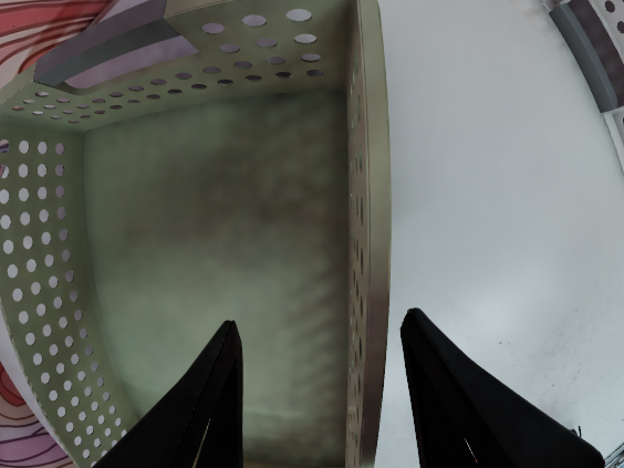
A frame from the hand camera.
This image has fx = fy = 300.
What's the 3D distance the green basket located at (158,175) to the spot at pixel (84,297)? Report lengths in millimetres.
Answer: 112
Which is nearer to the camera, would you say: the white basket located at (623,144) or the spot at pixel (500,451)?
Answer: spot at pixel (500,451)
what depth is the green basket located at (158,175) at
Report lengths in millimetres.
Answer: 162
does the camera sit more than 300 mm from the spot at pixel (177,87)
Answer: No
Depth of the spot at pixel (456,6) from the viewer? Report lengths in millimetres.
Answer: 125
